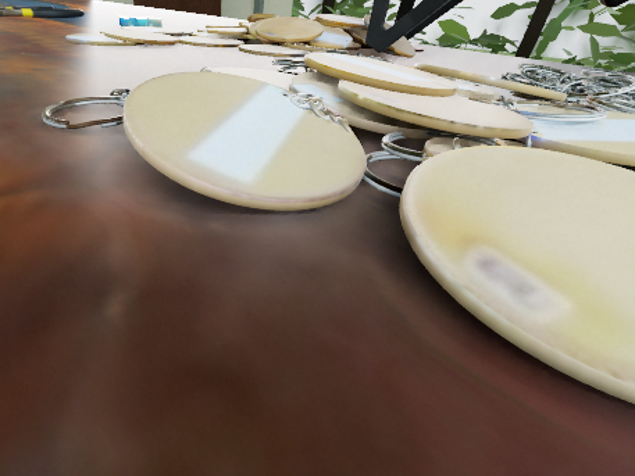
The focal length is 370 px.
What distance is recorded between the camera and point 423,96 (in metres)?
0.113

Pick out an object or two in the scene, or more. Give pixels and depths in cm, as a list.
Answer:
- key tag (281, 161): 6.9 cm
- blank wooden tag (138, 39): 21.8 cm

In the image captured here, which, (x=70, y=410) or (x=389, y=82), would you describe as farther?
(x=389, y=82)

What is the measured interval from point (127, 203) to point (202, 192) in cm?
1.4

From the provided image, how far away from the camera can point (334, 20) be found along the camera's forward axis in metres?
0.302

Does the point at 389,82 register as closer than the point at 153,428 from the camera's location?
No

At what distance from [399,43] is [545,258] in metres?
0.301

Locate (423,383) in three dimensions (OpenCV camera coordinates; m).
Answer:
(0.010, 0.014, 0.040)

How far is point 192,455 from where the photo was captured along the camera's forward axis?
0.094 feet

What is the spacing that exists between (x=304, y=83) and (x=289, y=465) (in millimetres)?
105

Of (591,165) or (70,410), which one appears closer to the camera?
(70,410)

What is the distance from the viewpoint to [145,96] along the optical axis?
69mm

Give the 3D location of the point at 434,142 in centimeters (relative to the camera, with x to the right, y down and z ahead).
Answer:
(2.6, -2.4, 9.7)

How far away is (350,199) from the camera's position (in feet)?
0.243

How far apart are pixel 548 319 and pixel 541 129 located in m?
0.081

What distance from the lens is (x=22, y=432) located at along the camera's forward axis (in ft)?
0.087

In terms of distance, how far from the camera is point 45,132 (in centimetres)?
7.9

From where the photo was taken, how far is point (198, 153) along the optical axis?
2.42 inches
